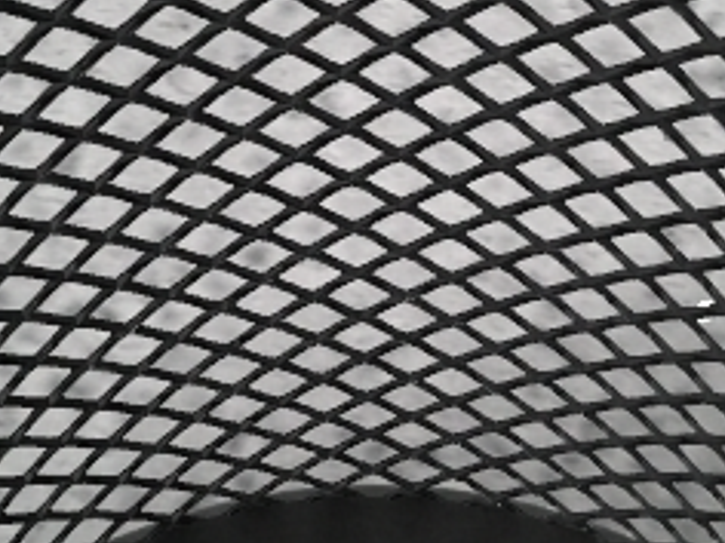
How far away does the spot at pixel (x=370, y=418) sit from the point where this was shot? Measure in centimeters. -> 17.5 cm
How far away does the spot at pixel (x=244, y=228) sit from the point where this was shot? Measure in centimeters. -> 11.1 cm
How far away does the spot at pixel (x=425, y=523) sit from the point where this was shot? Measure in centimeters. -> 13.2 cm
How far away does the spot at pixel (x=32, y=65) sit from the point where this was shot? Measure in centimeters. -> 9.8 cm
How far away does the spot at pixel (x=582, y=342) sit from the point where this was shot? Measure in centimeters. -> 18.0 cm
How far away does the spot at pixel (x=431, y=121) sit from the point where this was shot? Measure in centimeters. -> 10.4 cm
